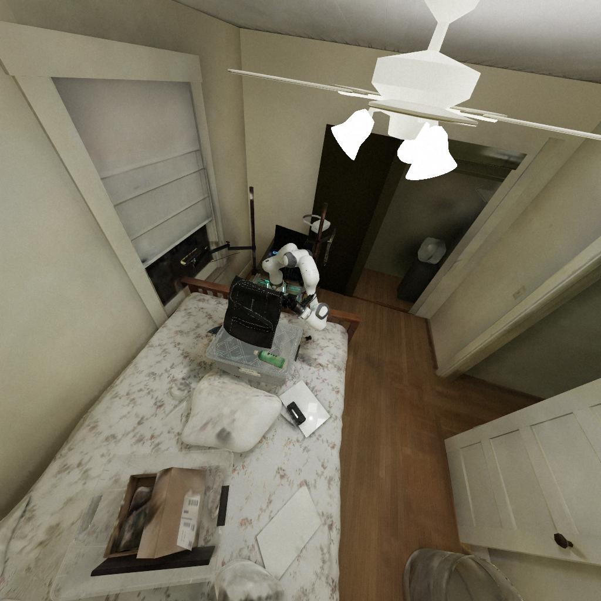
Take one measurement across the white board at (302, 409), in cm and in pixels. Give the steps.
Actual span ≈ 19.9 cm
Endpoints: (292, 417), (316, 399)
Span in pixels = √((316 − 292)² + (417 − 399)²) = 30 px
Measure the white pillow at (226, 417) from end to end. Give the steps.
Actual span ≈ 47.3 cm
Endpoints: (191, 400), (262, 435)
Span in pixels = √((262 − 191)² + (435 − 400)²) = 79 px
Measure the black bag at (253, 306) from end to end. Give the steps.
Actual span ≈ 35.1 cm
Endpoints: (244, 341), (259, 285)
Span in pixels = √((259 − 244)² + (341 − 285)²) = 58 px
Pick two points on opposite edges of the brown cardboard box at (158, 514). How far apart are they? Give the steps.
Actual span ≈ 36.2 cm
Endpoints: (118, 510), (201, 519)
Span in pixels = √((201 − 118)² + (519 − 510)²) = 83 px
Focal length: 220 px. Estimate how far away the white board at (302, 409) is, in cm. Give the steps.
Depth = focal length × actual span / span in pixels = 220 × 19.9 / 30 = 145.9 cm
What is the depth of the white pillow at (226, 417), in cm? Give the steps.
Depth = focal length × actual span / span in pixels = 220 × 47.3 / 79 = 131.7 cm
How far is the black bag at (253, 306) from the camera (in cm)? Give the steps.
Depth = focal length × actual span / span in pixels = 220 × 35.1 / 58 = 133.1 cm
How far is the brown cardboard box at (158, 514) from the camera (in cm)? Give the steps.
Depth = focal length × actual span / span in pixels = 220 × 36.2 / 83 = 96.0 cm
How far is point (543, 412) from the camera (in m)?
1.36
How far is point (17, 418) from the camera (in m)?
1.10
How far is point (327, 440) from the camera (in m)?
1.32
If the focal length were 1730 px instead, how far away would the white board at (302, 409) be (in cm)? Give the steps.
Depth = focal length × actual span / span in pixels = 1730 × 19.9 / 30 = 1147.6 cm
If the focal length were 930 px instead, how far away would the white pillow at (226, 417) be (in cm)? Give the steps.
Depth = focal length × actual span / span in pixels = 930 × 47.3 / 79 = 556.8 cm
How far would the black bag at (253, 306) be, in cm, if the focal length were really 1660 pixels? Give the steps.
Depth = focal length × actual span / span in pixels = 1660 × 35.1 / 58 = 1004.6 cm
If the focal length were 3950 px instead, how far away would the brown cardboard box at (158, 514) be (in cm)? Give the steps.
Depth = focal length × actual span / span in pixels = 3950 × 36.2 / 83 = 1722.8 cm
